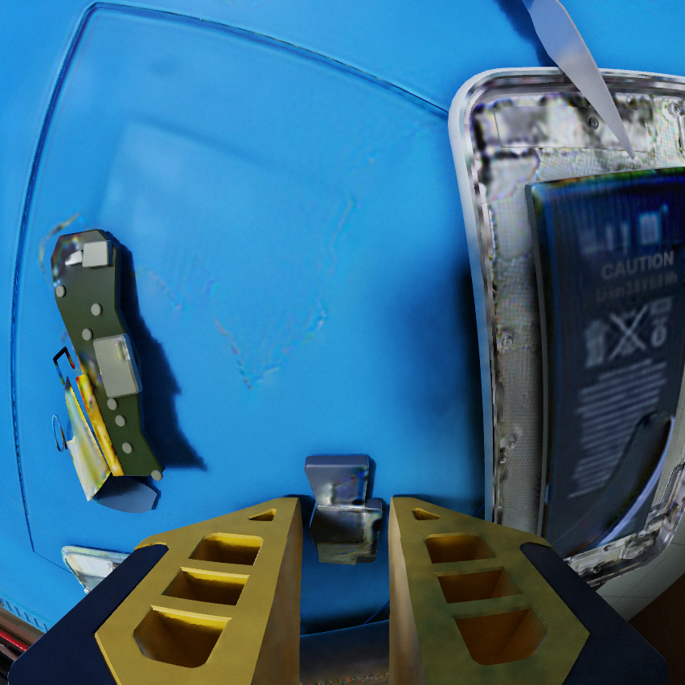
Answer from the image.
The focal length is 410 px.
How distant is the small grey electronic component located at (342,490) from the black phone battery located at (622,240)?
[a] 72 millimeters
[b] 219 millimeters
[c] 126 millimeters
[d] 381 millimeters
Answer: [a] 72 millimeters
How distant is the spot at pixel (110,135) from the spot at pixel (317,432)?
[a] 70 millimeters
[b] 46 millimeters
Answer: [a] 70 millimeters
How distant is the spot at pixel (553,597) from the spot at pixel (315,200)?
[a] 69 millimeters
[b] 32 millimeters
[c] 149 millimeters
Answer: [a] 69 millimeters
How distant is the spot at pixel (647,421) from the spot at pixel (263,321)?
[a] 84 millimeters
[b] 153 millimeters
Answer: [a] 84 millimeters
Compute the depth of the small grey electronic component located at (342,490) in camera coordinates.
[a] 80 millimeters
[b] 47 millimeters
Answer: [a] 80 millimeters
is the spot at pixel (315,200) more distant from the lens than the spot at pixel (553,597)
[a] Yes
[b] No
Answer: [a] Yes
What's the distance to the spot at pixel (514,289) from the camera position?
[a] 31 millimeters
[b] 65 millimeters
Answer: [b] 65 millimeters
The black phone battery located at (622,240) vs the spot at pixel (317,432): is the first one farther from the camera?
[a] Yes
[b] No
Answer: [b] No
